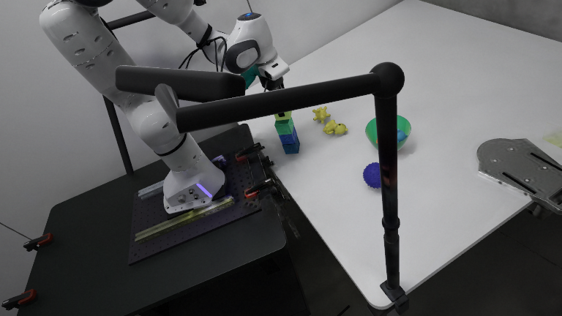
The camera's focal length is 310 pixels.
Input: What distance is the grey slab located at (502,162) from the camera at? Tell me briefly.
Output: The camera is 94.4 cm from the grey slab located at (502,162).
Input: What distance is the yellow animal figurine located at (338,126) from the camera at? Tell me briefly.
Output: The camera is 121.7 cm from the yellow animal figurine located at (338,126).
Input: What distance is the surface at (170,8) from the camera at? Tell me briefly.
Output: The camera is 70.3 cm from the surface at (170,8).
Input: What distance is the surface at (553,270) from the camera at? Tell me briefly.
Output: The camera is 137.0 cm from the surface at (553,270).
